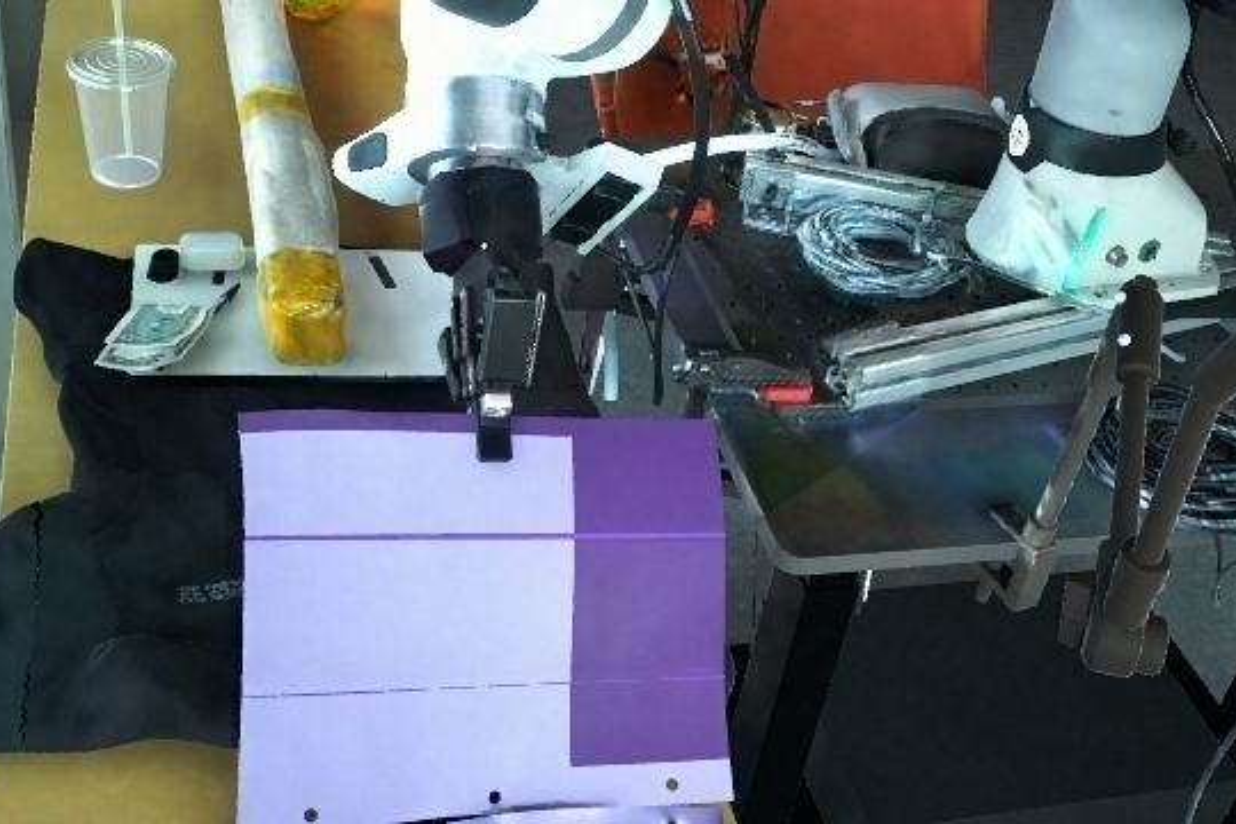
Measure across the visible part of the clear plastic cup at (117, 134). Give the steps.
True size ≈ 7.3 cm
Endpoints: (82, 134), (166, 136)
Apparent size = √((166 - 82)² + (136 - 134)²) = 84 px
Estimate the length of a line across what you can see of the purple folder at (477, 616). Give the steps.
True size ≈ 28.7 cm
Endpoints: (242, 616), (725, 616)
Apparent size = 725 - 242 = 483 px
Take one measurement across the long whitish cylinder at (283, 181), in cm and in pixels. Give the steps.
True size ≈ 7.2 cm
Endpoints: (247, 186), (329, 176)
Apparent size = √((329 - 247)² + (186 - 176)²) = 83 px
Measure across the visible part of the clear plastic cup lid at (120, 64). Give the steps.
True size ≈ 9.6 cm
Endpoints: (64, 64), (176, 64)
Apparent size = 176 - 64 = 112 px
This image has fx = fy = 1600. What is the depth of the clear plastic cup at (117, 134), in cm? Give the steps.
Depth = focal length · true size / apparent size = 1600 · 7.3 / 84 = 139.0 cm
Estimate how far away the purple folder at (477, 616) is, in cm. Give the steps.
Depth = focal length · true size / apparent size = 1600 · 28.7 / 483 = 95.1 cm
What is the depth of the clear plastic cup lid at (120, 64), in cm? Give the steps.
Depth = focal length · true size / apparent size = 1600 · 9.6 / 112 = 137.1 cm
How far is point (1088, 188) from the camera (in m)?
1.28
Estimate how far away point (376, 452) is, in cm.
92.6
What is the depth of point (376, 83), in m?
1.76
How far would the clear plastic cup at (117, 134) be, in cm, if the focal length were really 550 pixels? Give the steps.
Depth = focal length · true size / apparent size = 550 · 7.3 / 84 = 47.8 cm
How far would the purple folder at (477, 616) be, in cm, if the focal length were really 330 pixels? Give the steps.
Depth = focal length · true size / apparent size = 330 · 28.7 / 483 = 19.6 cm
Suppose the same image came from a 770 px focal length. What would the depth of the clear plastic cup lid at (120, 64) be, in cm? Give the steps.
Depth = focal length · true size / apparent size = 770 · 9.6 / 112 = 66.0 cm
